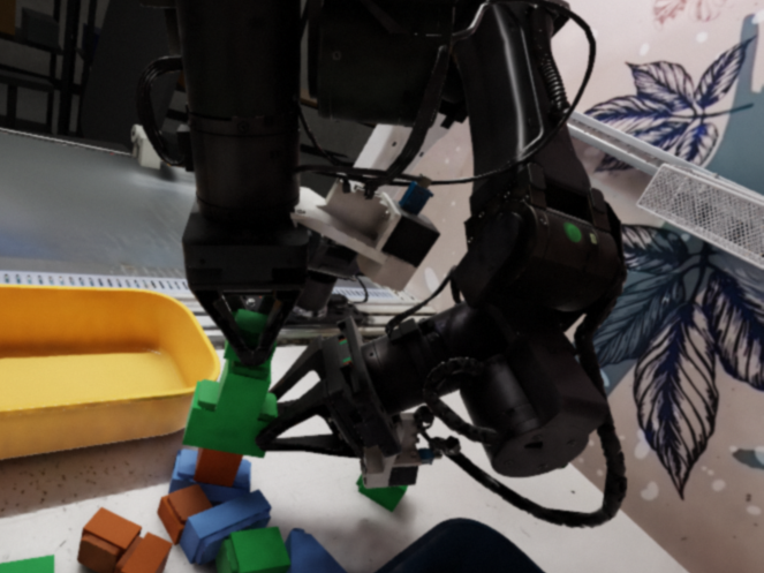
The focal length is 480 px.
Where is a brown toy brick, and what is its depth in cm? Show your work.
Location: (178, 514)
Opposite edges: (162, 524), (208, 499)
Size in the image = √((208 − 162)² + (524 − 499)²) = 52 px
Actual size ≈ 3.9 cm
Depth = focal length × actual size ÷ size in the image = 480 × 3.9 ÷ 52 = 36.0 cm
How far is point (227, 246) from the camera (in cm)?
24.5
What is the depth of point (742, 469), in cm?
57.0
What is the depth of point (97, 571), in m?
0.324
